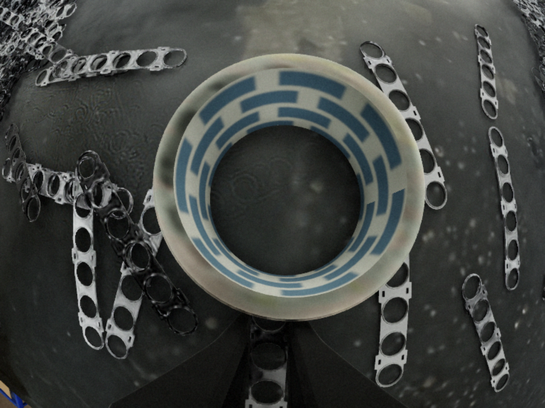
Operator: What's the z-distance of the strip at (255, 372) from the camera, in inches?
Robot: Maybe 3.9 inches.
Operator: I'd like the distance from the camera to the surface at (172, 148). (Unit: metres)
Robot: About 0.081 metres.
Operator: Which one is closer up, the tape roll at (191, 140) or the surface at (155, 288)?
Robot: I'd say the tape roll at (191, 140).
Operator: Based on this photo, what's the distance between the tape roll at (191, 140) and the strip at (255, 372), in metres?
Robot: That's roughly 0.101 metres.
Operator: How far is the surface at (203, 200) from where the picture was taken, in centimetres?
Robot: 11.6 centimetres or so.
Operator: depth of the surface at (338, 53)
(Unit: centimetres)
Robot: About 14.3 centimetres from the camera.
